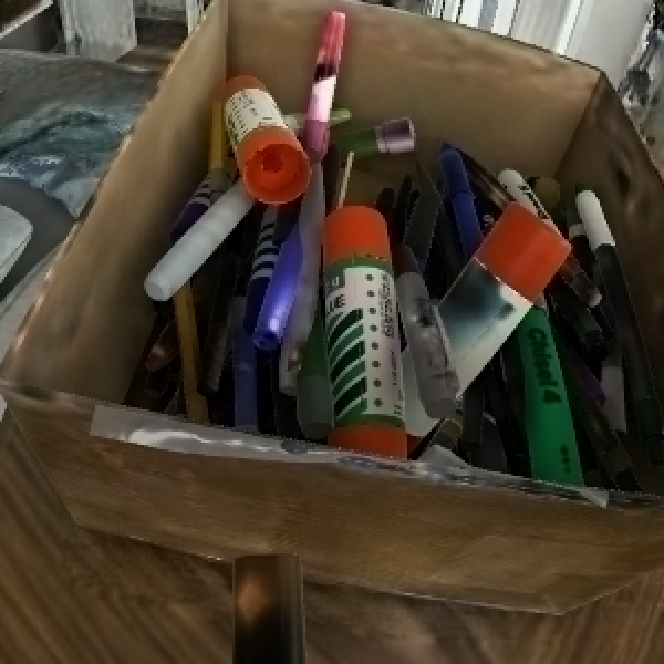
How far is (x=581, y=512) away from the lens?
0.400ft

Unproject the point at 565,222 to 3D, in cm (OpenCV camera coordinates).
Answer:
(11.1, -5.0, 25.5)

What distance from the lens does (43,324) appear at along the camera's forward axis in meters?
0.121

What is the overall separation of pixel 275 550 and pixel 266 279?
0.301ft

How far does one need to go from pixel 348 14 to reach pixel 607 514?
9.52 inches

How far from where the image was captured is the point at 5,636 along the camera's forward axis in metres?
0.160

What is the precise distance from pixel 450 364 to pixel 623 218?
5.03 inches

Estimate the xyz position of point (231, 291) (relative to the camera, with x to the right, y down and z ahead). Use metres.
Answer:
(-0.038, -0.016, 0.218)

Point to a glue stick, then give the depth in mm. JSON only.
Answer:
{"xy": [381, 421], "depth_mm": 178}

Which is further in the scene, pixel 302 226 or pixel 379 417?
pixel 302 226

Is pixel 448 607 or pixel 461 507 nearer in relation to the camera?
pixel 461 507

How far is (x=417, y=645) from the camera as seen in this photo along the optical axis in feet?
0.622

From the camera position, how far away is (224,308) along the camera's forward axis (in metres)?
0.212

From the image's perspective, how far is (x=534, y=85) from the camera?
27.5 cm

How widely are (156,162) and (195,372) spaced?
0.076 metres

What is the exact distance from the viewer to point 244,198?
21.8cm

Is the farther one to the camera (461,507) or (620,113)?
(620,113)

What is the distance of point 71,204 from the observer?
93.7 centimetres
